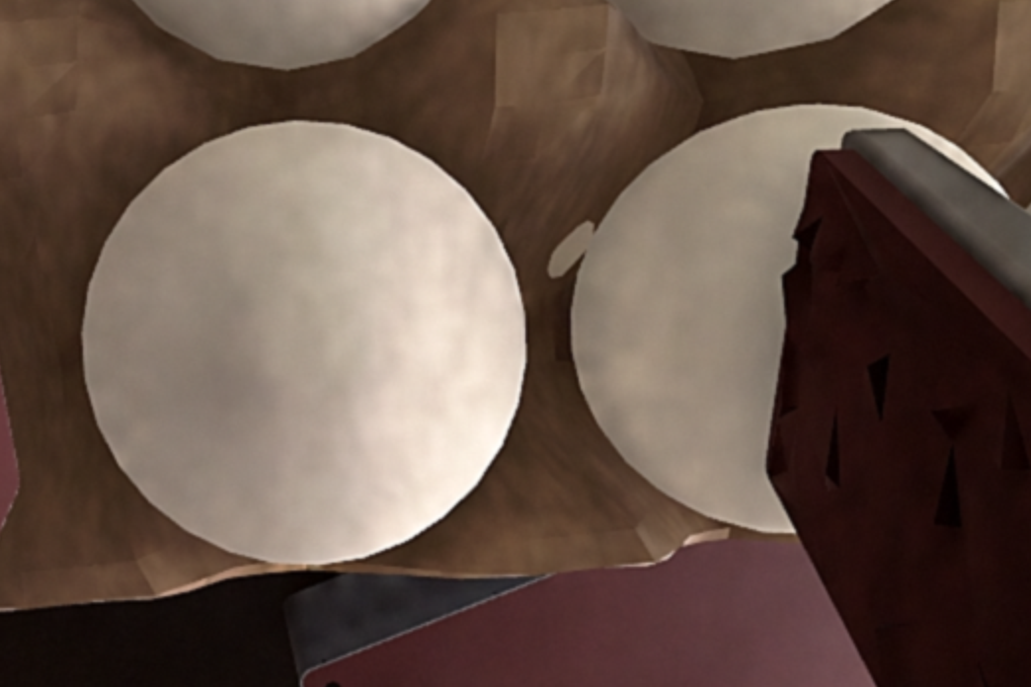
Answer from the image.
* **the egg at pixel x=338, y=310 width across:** 1.5 inches
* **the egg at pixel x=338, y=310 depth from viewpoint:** 4.0 inches
